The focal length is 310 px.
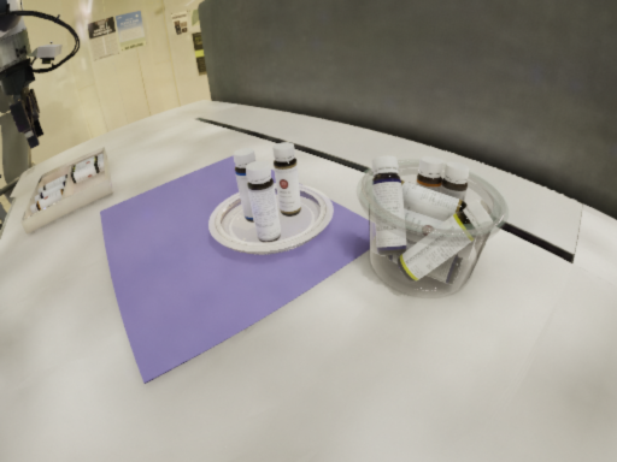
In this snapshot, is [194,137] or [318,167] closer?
[318,167]

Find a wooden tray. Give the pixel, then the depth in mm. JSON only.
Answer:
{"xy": [75, 199], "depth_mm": 402}

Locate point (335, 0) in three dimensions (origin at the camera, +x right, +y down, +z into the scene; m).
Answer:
(0.057, -0.483, 0.516)

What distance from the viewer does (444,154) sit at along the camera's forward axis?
46.7cm

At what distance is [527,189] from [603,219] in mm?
129

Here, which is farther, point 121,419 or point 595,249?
point 595,249

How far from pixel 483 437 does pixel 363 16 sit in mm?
653

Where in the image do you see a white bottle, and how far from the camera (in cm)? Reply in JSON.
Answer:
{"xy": [291, 205], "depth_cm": 32.5}

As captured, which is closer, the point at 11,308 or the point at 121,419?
the point at 121,419

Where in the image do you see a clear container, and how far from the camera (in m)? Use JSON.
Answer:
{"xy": [398, 249], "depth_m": 0.212}

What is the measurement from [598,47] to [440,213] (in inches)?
14.46

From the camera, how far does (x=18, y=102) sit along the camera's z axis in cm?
33.1

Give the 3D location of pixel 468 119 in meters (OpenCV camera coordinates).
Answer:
(0.271, -0.189, 0.450)

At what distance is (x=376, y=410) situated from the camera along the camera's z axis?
0.16 m

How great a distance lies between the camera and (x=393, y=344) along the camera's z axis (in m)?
0.20

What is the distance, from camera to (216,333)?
21.4 centimetres

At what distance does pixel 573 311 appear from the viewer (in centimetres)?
19.0

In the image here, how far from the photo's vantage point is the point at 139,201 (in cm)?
40.6

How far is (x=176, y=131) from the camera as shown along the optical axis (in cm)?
72.7

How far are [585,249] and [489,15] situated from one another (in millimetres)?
360
